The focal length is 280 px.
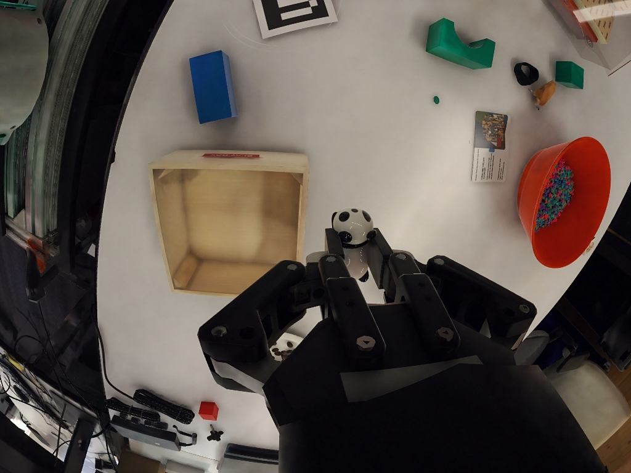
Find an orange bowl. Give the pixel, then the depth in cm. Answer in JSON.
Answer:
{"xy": [586, 196], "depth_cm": 25.6}

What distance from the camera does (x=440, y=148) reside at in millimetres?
262

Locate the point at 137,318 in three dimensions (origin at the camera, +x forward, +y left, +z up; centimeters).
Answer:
(34.4, 26.6, -12.3)

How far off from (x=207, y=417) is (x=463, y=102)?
0.64m

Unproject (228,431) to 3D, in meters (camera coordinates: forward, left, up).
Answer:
(0.519, 0.204, -0.460)

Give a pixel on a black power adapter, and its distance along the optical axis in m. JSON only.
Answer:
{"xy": [132, 427], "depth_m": 0.499}

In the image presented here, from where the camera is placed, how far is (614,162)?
0.27m

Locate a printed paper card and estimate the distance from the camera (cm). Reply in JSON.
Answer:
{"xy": [486, 123], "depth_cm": 24.7}

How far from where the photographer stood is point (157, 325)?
0.35 meters

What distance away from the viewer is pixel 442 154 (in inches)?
10.44

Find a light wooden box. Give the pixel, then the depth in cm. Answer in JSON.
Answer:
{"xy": [255, 204], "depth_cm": 27.5}

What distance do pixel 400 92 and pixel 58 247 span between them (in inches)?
19.71

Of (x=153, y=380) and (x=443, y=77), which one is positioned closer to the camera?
(x=443, y=77)

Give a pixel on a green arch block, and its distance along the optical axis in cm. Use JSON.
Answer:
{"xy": [447, 48], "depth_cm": 18.9}

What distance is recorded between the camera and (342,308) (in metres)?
0.09

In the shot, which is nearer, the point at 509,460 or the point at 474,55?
the point at 509,460

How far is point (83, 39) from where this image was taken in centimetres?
17.0

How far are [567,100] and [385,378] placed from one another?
1.387 feet

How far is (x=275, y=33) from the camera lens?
20.1cm

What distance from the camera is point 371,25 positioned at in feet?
0.67

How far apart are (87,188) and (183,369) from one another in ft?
3.41

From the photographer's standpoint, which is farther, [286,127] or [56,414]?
[56,414]

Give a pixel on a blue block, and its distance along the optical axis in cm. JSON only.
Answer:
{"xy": [220, 92], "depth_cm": 19.9}
